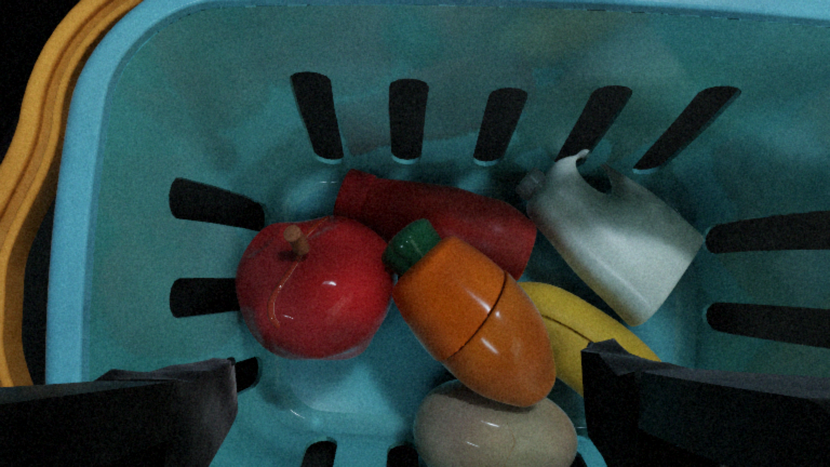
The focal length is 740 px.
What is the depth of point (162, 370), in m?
0.133
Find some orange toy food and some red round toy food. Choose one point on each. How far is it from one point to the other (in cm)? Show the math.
Orange toy food: at (496, 341), depth ≈ 24.9 cm
Red round toy food: at (284, 296), depth ≈ 25.3 cm
Difference in the image plane ≈ 7.3 cm
Depth difference = 25.3 − 24.9 = 0.4 cm
Distance = √(difference in the image plane² + depth difference²) = √(7.3² + 0.4²) = 7.3 cm
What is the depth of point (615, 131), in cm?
26.7
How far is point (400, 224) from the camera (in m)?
0.286
